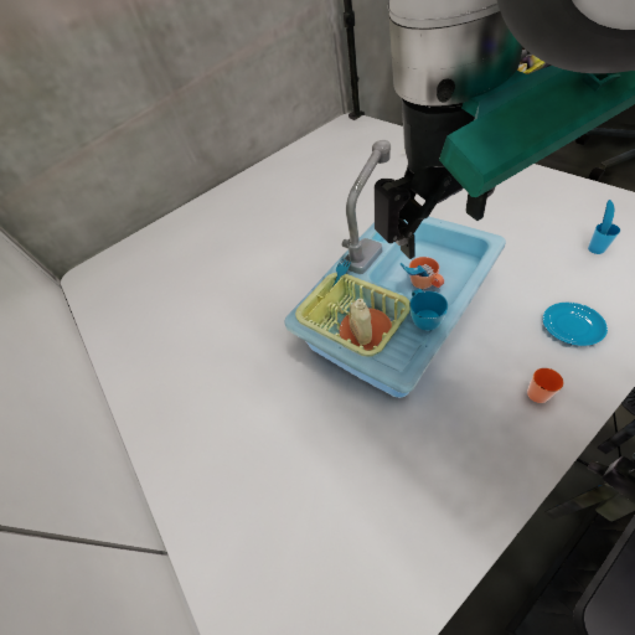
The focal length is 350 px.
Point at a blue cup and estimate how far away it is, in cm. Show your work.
Position in the image: (427, 310)
Edges: (424, 329), (430, 291)
Size in the image = sqrt((430 - 424)^2 + (329 - 291)^2) = 38 px
Physical size ≈ 6.5 cm
Distance from the camera = focal length * physical size / size in the image = 350 * 6.5 / 38 = 59.9 cm
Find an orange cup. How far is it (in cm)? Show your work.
Position in the image: (547, 377)
Edges: (529, 397), (556, 370)
Size in the image = sqrt((556 - 529)^2 + (397 - 370)^2) = 38 px
Physical size ≈ 6.0 cm
Distance from the camera = focal length * physical size / size in the image = 350 * 6.0 / 38 = 55.3 cm
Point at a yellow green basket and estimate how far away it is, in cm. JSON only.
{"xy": [323, 298], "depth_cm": 65.8}
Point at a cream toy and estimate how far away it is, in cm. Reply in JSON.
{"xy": [360, 324], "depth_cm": 59.4}
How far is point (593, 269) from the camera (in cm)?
70.2
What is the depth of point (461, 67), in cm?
21.9
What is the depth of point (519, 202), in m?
0.865
